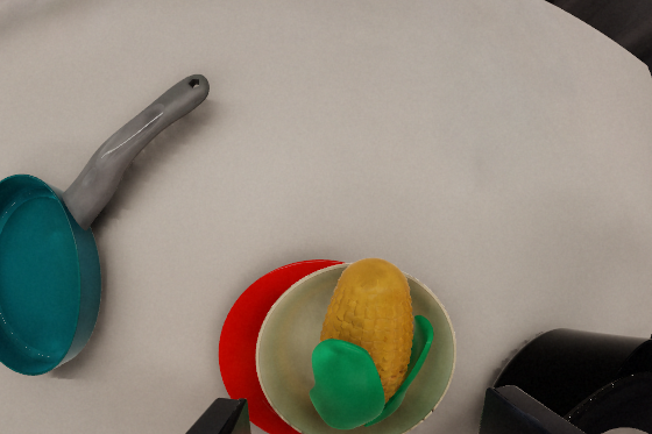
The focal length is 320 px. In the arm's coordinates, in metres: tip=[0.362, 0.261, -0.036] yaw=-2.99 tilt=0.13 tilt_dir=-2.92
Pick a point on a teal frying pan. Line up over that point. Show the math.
Teal frying pan: pixel (22, 220)
Going straight down, the gripper lands at: (342, 379)
Offset right in the picture ~ -0.195 m
Offset up in the picture ~ 0.056 m
Picture right, in the arm's axes = (cos(yaw), sin(yaw)) = (cos(-2.99), sin(-2.99)) = (-0.989, -0.151)
Picture up, in the arm's axes = (-sin(yaw), cos(yaw)) = (0.151, -0.989)
Move = offset right * picture right + offset up * picture up = -0.195 * (-0.989, -0.151) + 0.056 * (0.151, -0.989) = (0.201, -0.026) m
Target = tip + move = (0.362, 0.261) + (0.201, -0.026) = (0.563, 0.235) m
Distance to move = sqrt(0.201**2 + (-0.026)**2) = 0.203 m
Lined up before moving (within 0.02 m)? 0.203 >= 0.02, so no
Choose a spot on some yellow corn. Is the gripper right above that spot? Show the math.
Yellow corn: pixel (358, 315)
Going straight down, the gripper lands at: (342, 379)
Offset right in the picture ~ 0.005 m
Offset up in the picture ~ 0.022 m
Picture right, in the arm's axes = (cos(yaw), sin(yaw)) = (cos(-2.99), sin(-2.99)) = (-0.989, -0.151)
Picture up, in the arm's axes = (-sin(yaw), cos(yaw)) = (0.151, -0.989)
Move = offset right * picture right + offset up * picture up = 0.005 * (-0.989, -0.151) + 0.022 * (0.151, -0.989) = (-0.002, -0.023) m
Target = tip + move = (0.362, 0.261) + (-0.002, -0.023) = (0.360, 0.238) m
Distance to move = sqrt((-0.002)**2 + (-0.023)**2) = 0.023 m
Lined up (within 0.02 m)? 0.023 >= 0.02, so no
